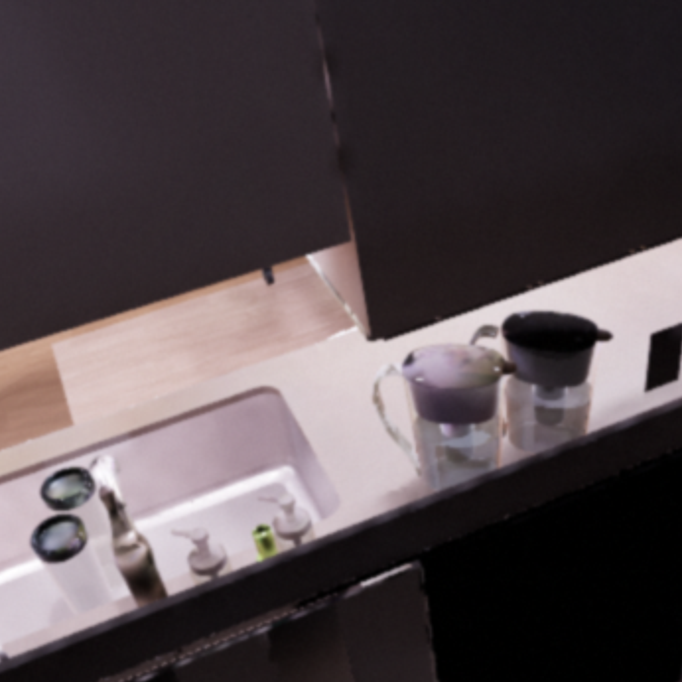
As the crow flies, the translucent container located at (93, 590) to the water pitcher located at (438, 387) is 0.73 metres.
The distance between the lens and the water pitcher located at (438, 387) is 1.48 metres.
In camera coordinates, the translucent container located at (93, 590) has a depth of 1.69 metres.
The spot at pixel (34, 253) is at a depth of 1.06 metres.
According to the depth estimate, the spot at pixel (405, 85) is 1.11 metres from the camera.
